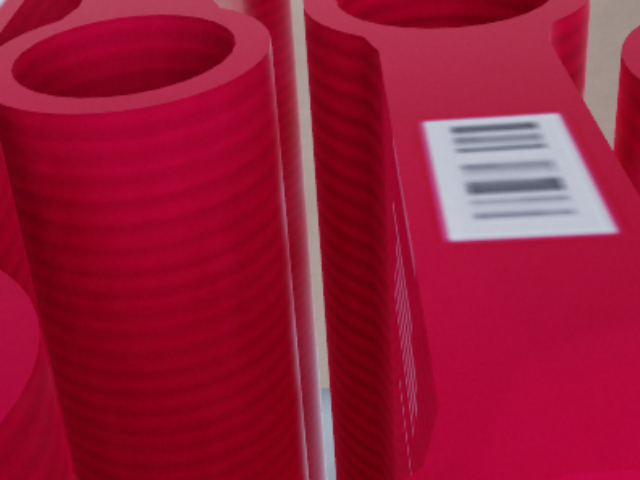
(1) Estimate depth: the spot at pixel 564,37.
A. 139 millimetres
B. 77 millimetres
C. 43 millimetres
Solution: A
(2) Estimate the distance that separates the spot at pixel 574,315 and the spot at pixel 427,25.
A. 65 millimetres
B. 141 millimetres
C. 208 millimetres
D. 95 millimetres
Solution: D
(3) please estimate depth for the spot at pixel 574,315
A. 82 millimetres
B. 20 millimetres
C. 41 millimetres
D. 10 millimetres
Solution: A
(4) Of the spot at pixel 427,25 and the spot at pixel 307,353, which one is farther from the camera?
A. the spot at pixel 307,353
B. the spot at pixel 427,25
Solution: A
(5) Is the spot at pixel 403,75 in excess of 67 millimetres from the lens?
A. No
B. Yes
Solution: B
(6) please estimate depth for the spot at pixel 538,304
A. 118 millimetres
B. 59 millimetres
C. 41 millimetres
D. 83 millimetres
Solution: D
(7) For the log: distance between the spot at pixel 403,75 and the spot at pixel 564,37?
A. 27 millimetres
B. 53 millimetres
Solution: A
